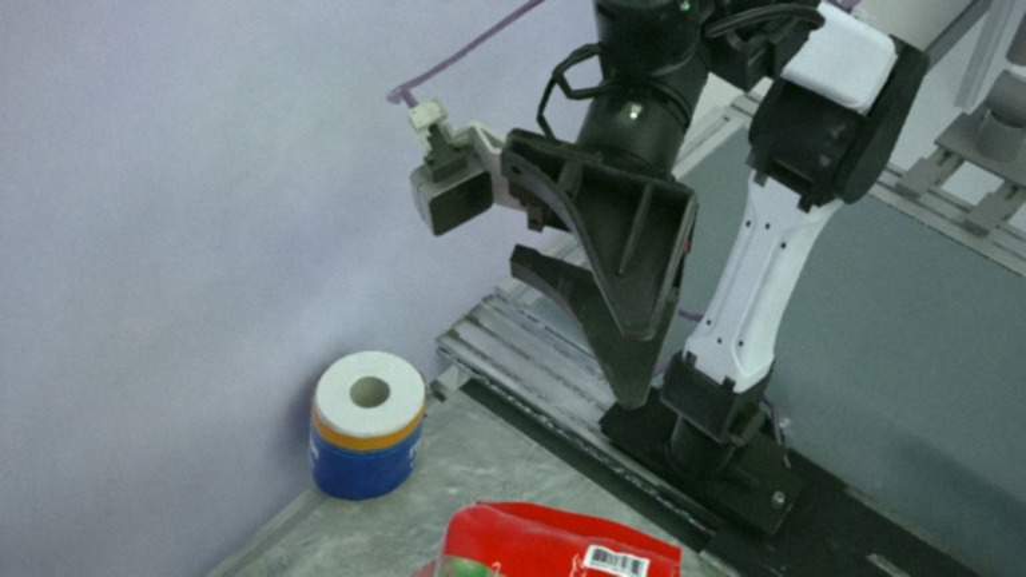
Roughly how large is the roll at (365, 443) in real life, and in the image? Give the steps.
True span ≈ 13.8 cm
Edges: (362, 500), (371, 351)
Span in pixels = √((371 − 362)² + (500 − 351)²) = 149 px
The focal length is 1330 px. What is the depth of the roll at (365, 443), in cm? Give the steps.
Distance = focal length × true span ÷ span in pixels = 1330 × 13.8 ÷ 149 = 123.2 cm
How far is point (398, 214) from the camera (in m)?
1.191
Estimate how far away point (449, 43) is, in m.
1.113
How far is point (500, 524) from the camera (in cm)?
71.7
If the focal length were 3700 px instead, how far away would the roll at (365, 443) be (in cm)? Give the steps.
Distance = focal length × true span ÷ span in pixels = 3700 × 13.8 ÷ 149 = 342.7 cm
